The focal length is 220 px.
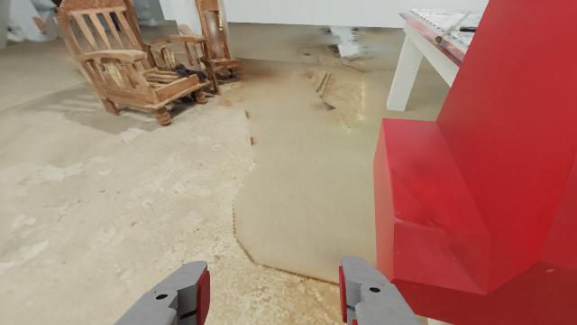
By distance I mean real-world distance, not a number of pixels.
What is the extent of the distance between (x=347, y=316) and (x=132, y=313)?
0.123 metres

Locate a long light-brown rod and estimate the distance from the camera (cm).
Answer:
(441, 38), 83.1 cm

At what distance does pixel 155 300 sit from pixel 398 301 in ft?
0.431

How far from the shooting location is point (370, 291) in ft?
0.412

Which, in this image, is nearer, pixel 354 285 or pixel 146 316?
pixel 146 316

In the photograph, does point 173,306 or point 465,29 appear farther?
point 465,29

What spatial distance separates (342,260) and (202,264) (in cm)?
11.1

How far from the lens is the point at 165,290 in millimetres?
134

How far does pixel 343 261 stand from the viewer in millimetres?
174

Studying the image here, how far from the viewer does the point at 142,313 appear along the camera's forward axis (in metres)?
0.111

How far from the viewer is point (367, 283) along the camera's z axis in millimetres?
138

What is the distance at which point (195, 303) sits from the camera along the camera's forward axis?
0.143 meters

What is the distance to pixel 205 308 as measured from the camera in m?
0.157

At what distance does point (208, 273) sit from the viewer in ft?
0.561

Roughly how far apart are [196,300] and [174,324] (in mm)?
36

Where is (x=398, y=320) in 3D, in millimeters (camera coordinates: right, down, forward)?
(50, 71, 100)

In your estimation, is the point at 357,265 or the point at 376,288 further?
the point at 357,265

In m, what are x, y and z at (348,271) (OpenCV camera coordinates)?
(0.042, 0.076, 0.156)
